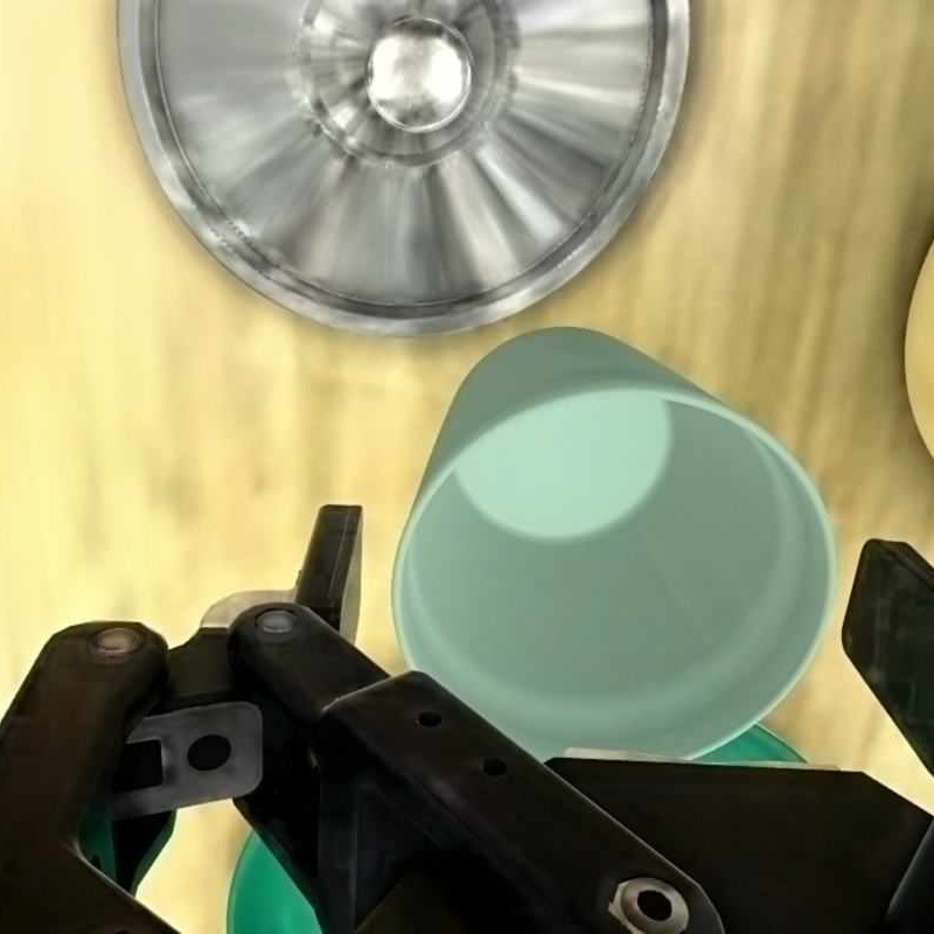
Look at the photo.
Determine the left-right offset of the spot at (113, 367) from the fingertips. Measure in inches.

Left: 4.3 inches

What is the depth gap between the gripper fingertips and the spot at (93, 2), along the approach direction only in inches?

Approximately 2.4 inches

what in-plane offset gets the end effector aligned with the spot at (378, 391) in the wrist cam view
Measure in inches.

Left: 1.8 inches, up: 0.4 inches

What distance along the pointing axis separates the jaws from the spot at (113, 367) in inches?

Approximately 2.4 inches

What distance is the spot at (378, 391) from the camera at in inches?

Approximately 8.9 inches

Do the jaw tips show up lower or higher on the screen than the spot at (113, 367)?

Lower

